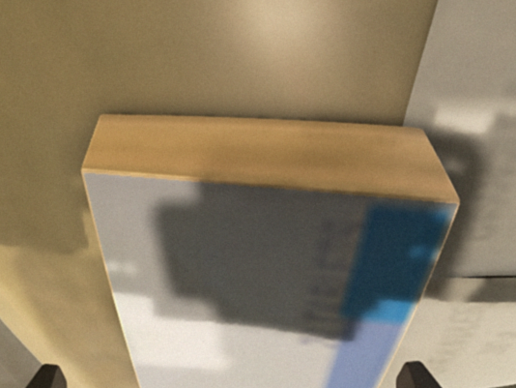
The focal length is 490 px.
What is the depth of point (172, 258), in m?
0.109
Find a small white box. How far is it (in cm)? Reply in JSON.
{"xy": [194, 257], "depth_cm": 10.7}
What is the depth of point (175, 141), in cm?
10.1
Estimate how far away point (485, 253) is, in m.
0.123
